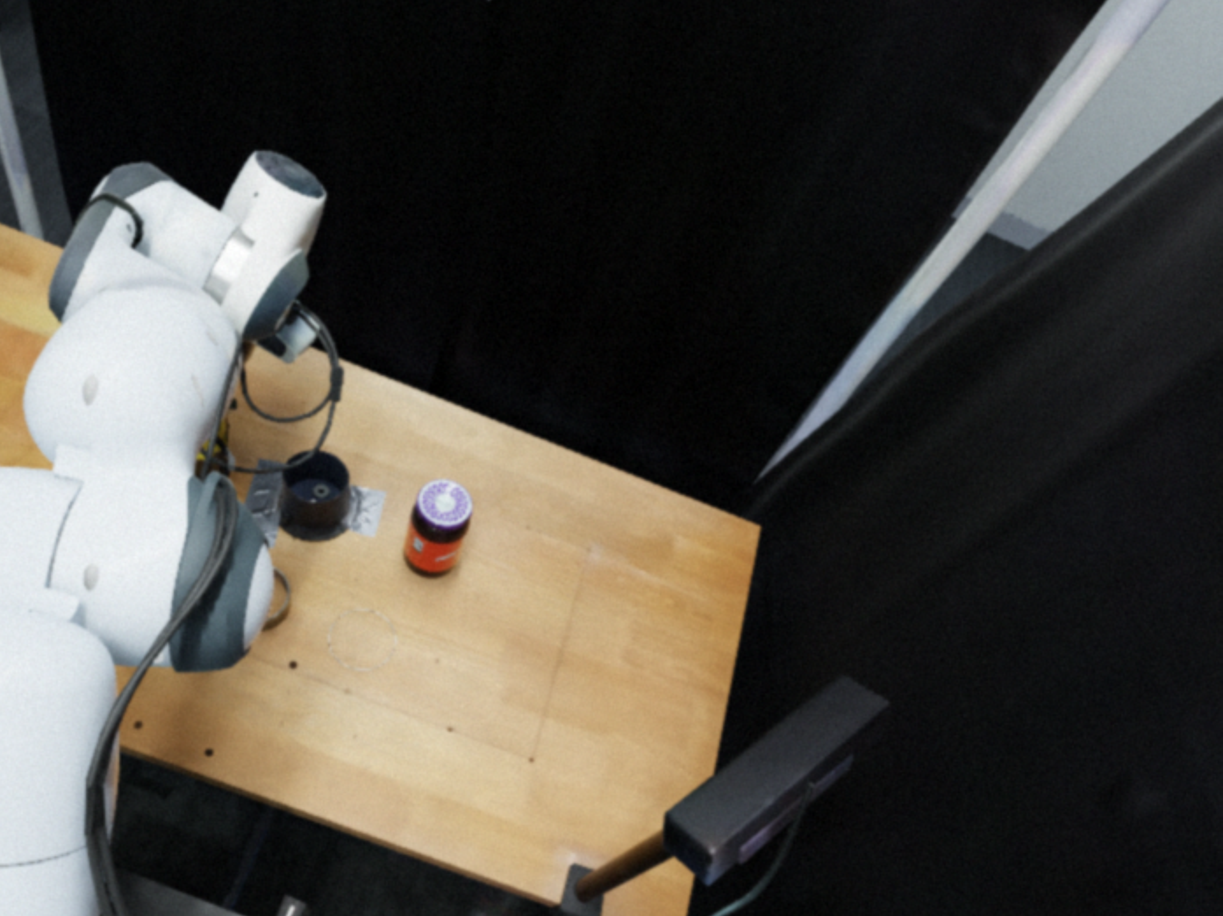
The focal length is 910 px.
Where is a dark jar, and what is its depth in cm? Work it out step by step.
Pixel: (418, 551)
Opposite edges: (405, 536), (461, 552)
Size in the image = √((461 - 405)² + (552 - 536)²) = 58 px
Real size ≈ 6.9 cm
Distance = focal length · real size / size in the image = 910 · 6.9 / 58 = 108.3 cm
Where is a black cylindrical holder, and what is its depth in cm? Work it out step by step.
Pixel: (332, 472)
Opposite edges: (282, 494), (349, 499)
Size in the image = √((349 - 282)² + (499 - 494)²) = 67 px
Real size ≈ 7.9 cm
Distance = focal length · real size / size in the image = 910 · 7.9 / 67 = 107.3 cm
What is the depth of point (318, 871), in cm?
176.4
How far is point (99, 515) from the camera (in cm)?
51.1
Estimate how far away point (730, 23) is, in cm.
102.5
